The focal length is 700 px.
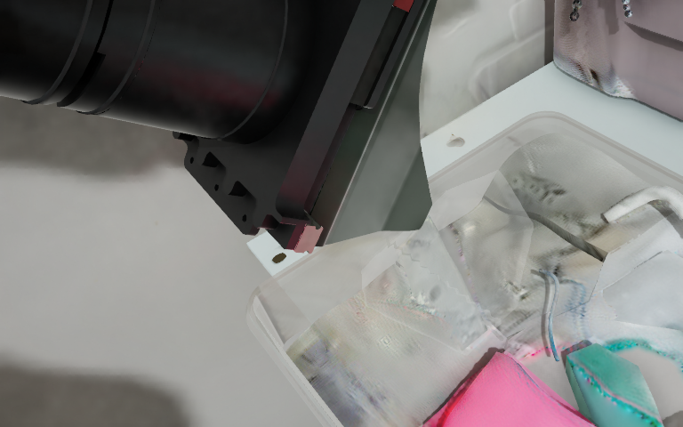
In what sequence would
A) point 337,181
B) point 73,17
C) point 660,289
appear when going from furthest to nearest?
1. point 660,289
2. point 337,181
3. point 73,17

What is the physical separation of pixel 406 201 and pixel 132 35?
0.453 feet

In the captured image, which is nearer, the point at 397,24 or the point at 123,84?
the point at 123,84

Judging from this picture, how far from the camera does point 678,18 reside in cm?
29.4

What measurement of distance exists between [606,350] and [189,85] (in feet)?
0.50

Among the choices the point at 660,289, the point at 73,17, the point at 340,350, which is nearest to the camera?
the point at 73,17

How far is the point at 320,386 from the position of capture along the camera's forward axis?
0.854 ft

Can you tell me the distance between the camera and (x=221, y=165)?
0.23 meters

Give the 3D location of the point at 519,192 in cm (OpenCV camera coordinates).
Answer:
(7.4, -0.9, 29.1)

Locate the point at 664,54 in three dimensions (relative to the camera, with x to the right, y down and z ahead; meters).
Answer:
(0.146, -0.072, 0.317)

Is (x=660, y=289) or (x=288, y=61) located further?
(x=660, y=289)

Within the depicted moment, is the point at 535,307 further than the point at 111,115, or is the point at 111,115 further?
the point at 535,307

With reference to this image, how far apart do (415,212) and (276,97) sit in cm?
10.6

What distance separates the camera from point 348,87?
0.618ft

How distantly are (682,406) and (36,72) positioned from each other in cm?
21.1

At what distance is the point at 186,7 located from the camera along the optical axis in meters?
0.16

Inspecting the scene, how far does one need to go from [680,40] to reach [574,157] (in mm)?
73

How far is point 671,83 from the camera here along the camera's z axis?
0.32 meters

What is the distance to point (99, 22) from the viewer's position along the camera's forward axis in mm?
152

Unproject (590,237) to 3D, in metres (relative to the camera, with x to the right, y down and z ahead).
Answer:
(0.094, 0.009, 0.265)

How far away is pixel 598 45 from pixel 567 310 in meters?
0.16

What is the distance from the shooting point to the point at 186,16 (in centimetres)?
16.3

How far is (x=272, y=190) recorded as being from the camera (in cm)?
19.5
